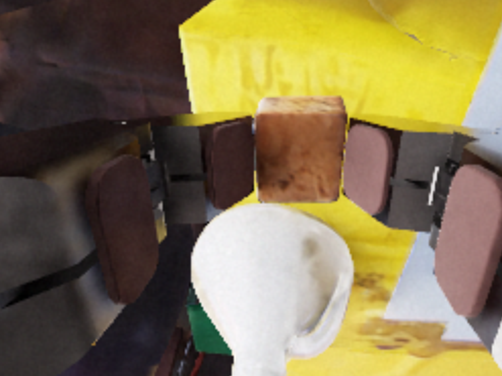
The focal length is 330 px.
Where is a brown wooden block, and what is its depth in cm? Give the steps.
Location: (287, 153)
Edges: (300, 95), (300, 203)
Span in the image = 203 - 95 = 108 px
Real span ~ 4.6 cm
Depth = focal length * real span / span in the image = 330 * 4.6 / 108 = 14.1 cm
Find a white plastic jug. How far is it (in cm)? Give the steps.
Location: (269, 305)
Edges: (250, 203), (301, 359)
Span in the image = sqrt((301 - 250)**2 + (359 - 203)**2) = 164 px
Real span ~ 13.5 cm
Depth = focal length * real span / span in the image = 330 * 13.5 / 164 = 27.2 cm
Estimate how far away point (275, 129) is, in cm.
13.1
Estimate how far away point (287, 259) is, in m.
0.27
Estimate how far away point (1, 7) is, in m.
0.69
